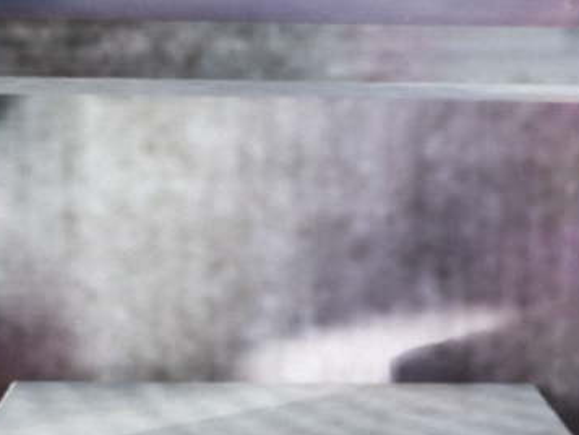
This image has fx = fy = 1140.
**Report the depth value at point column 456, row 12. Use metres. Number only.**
0.150

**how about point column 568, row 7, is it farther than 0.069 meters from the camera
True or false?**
True

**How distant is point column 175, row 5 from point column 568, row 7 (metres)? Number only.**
0.051

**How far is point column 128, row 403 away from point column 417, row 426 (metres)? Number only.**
0.036

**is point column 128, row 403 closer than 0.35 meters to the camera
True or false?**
True

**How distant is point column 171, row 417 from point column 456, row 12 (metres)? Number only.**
0.064

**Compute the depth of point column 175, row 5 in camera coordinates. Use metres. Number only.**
0.148

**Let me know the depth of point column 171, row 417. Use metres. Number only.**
0.138

